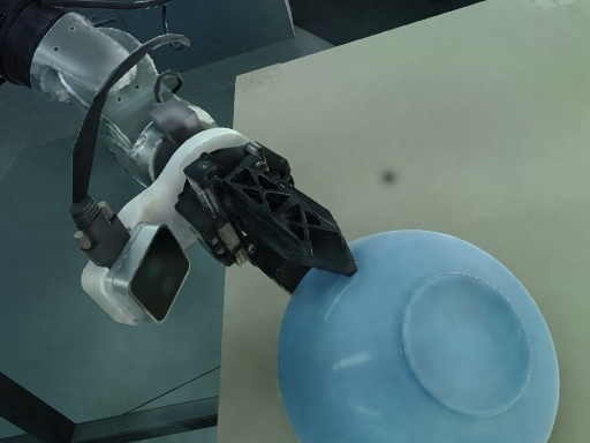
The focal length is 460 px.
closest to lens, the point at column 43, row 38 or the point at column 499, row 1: the point at column 43, row 38
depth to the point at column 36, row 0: 282 millimeters
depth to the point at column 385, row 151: 421 millimeters
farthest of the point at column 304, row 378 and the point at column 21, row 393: the point at column 21, row 393
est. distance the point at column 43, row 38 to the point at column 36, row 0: 25 millimeters
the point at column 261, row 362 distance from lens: 299 millimeters
